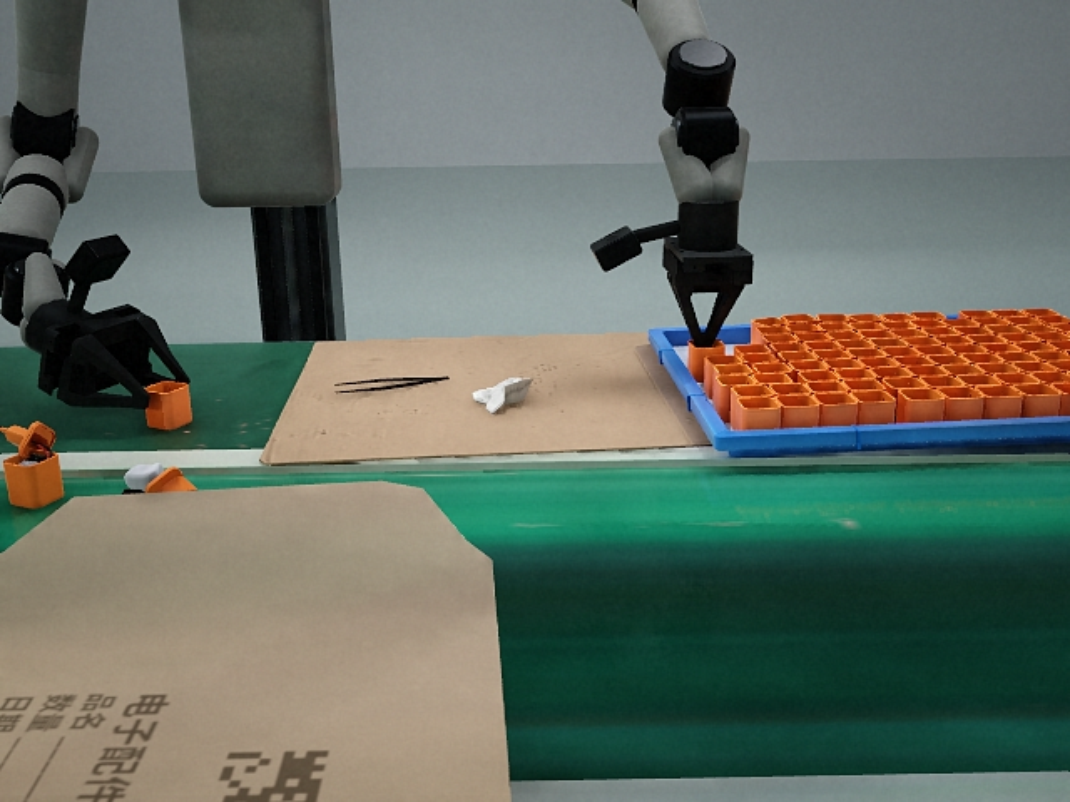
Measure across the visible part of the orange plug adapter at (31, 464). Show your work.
Real span ≈ 6.3 cm
Opposite edges: (26, 429), (37, 507)
Span in pixels = √((37 − 26)² + (507 − 429)²) = 79 px
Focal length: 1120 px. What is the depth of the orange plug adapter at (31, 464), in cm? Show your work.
Distance = focal length × real span ÷ span in pixels = 1120 × 6.3 ÷ 79 = 89.3 cm
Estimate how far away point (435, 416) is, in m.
1.01
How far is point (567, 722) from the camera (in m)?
0.58
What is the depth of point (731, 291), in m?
1.06
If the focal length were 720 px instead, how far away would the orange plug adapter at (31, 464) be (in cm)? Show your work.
Distance = focal length × real span ÷ span in pixels = 720 × 6.3 ÷ 79 = 57.4 cm
